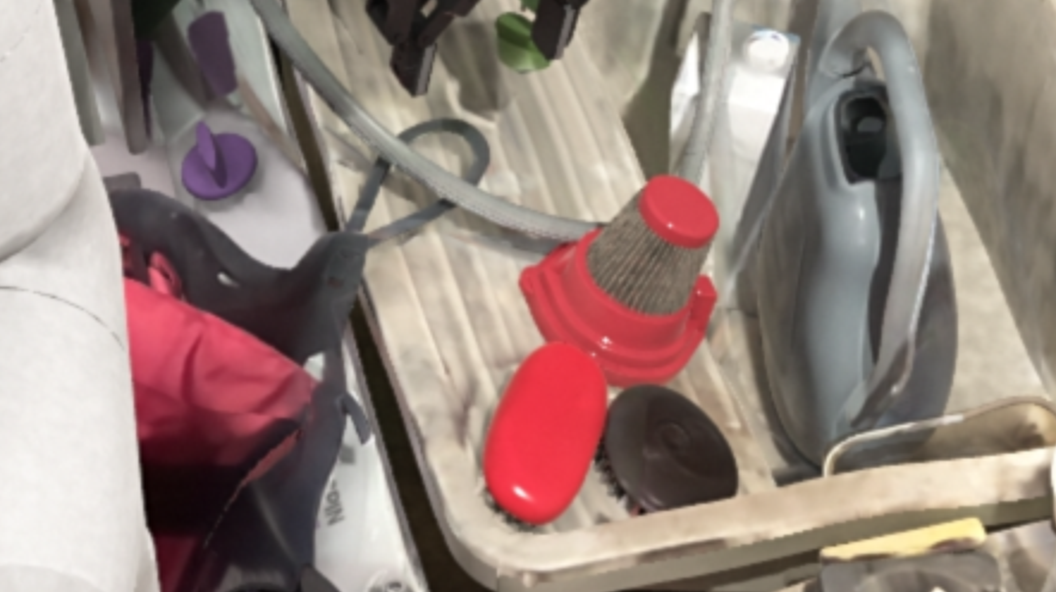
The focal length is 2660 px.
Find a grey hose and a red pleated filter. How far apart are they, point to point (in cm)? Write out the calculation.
Grey hose: at (426, 168), depth ≈ 150.1 cm
Red pleated filter: at (579, 297), depth ≈ 148.4 cm
Difference across the image ≈ 11.2 cm
Depth difference = 150.1 − 148.4 = 1.7 cm
Total distance = √(difference across the image² + depth difference²) = √(11.2² + 1.7²) = 11.3 cm
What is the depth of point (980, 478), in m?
1.38
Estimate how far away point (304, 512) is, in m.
1.44
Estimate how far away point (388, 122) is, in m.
1.59
